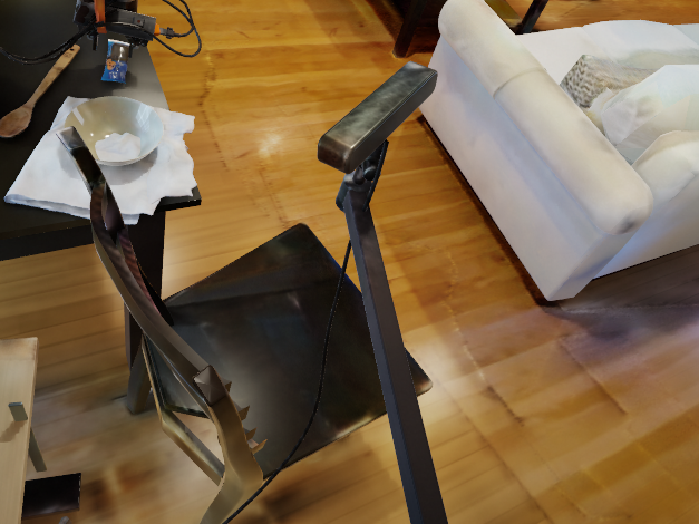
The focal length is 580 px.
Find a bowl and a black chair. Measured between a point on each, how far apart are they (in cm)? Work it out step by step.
Bowl: pixel (128, 114), depth ≈ 110.8 cm
Black chair: pixel (267, 337), depth ≈ 128.2 cm
Gap in the image plane ≈ 52.6 cm
Depth gap = 128.2 - 110.8 = 17.4 cm
Distance = √(gap in the image plane² + depth gap²) = √(52.6² + 17.4²) = 55.4 cm
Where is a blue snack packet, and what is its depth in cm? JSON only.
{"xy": [112, 71], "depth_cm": 122.8}
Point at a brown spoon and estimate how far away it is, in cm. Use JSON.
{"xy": [9, 124], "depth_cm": 108.0}
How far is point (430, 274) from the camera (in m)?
2.095
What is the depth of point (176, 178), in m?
1.068
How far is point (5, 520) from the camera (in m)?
0.716
